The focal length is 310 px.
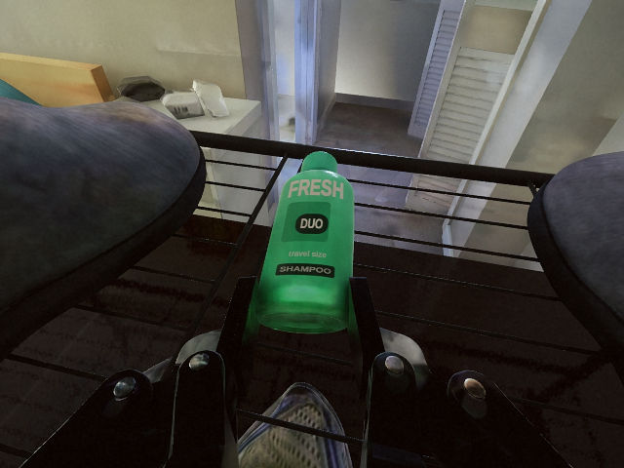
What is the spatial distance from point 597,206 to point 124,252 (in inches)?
9.61

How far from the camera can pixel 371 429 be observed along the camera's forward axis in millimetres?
70

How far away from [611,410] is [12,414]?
0.495 meters

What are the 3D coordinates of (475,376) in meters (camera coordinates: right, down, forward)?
(0.042, 0.037, 0.080)

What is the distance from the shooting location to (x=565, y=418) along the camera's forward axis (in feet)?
0.848

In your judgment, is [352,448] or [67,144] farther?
[352,448]

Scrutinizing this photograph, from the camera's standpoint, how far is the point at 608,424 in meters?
0.256

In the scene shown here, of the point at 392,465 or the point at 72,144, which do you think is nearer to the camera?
the point at 392,465

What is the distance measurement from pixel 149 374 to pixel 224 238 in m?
0.207

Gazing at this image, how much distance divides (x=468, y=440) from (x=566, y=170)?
0.189 m

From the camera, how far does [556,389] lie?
0.903 ft

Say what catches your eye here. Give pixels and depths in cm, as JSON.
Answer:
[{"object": "dark grey block", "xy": [141, 88], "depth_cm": 98.3}, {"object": "black metal shoe rack", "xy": [265, 146], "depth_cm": 28.4}]

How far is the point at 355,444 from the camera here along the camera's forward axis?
119mm

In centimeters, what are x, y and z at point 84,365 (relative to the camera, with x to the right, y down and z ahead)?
(-20.5, 11.8, 28.1)

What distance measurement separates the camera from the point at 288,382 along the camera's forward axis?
10.78 inches

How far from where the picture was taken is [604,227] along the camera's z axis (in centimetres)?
14.8

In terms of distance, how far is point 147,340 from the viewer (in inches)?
11.77

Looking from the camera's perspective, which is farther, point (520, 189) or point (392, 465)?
point (520, 189)
